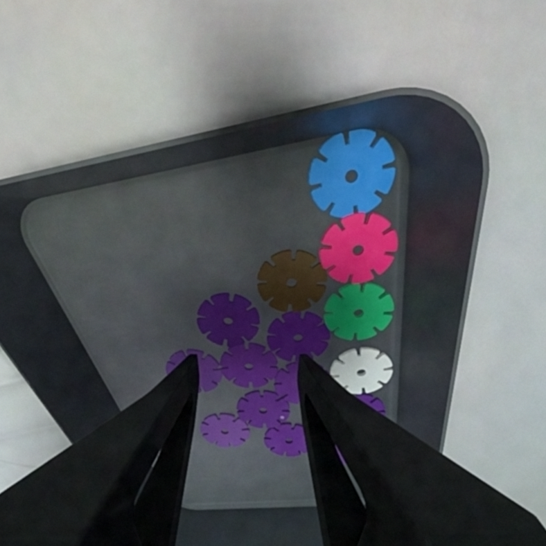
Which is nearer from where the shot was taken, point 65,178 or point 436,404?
point 65,178

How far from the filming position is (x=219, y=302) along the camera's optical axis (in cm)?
13.9

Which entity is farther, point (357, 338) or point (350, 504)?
point (357, 338)

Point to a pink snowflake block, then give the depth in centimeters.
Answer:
[368, 256], 13.1 centimeters

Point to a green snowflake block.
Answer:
(353,303)

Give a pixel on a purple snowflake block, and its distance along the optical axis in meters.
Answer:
(294, 323), 0.145 meters

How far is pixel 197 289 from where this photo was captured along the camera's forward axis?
13.8 cm

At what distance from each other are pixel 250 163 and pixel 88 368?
0.14 metres

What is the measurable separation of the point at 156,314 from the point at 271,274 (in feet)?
0.21

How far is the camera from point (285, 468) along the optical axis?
0.653ft

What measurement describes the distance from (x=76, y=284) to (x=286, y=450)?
0.540ft

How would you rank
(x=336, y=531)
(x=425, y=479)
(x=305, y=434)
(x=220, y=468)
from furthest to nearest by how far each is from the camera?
(x=220, y=468), (x=305, y=434), (x=336, y=531), (x=425, y=479)

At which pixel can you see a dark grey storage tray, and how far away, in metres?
(86,271), 0.133 metres

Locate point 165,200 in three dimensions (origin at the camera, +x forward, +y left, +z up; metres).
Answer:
(0.120, 0.048, 0.031)

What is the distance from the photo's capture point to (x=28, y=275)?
0.406 ft

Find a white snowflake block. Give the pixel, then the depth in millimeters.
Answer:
(366, 360), 156 millimeters

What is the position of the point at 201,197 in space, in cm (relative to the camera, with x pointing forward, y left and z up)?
(12.0, 3.2, 3.2)

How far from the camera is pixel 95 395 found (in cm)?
15.3

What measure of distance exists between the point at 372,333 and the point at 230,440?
118 millimetres

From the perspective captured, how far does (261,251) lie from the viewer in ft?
0.43

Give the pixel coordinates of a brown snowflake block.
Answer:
(305,289)

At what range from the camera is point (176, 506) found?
0.08 metres

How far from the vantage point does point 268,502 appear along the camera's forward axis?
0.713 ft
